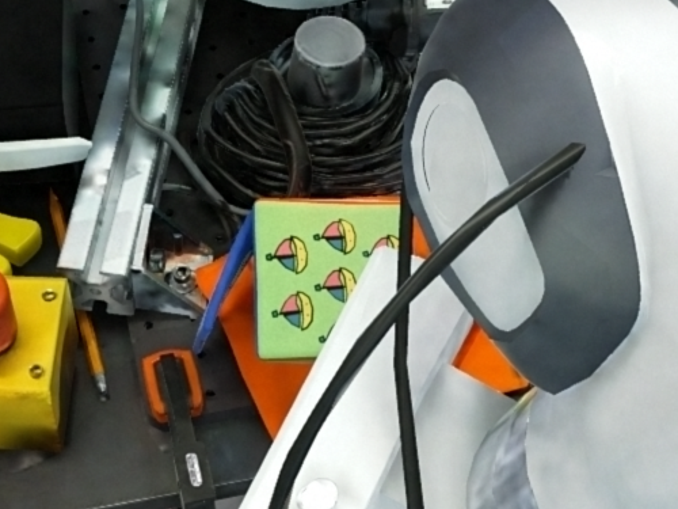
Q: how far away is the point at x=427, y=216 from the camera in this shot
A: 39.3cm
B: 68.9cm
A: A
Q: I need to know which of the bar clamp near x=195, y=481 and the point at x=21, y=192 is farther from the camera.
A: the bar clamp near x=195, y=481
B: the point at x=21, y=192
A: B
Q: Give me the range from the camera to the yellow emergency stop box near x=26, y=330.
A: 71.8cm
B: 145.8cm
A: A
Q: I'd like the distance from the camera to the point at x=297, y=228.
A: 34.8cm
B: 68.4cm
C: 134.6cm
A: B
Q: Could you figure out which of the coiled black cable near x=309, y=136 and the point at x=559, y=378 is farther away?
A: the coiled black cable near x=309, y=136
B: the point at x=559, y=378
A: A
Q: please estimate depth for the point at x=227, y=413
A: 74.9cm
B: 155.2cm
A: A
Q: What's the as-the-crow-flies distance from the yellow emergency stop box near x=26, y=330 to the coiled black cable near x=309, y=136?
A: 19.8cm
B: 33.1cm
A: A
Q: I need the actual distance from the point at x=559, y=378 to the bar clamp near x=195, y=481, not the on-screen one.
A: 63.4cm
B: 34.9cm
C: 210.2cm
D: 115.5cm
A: B
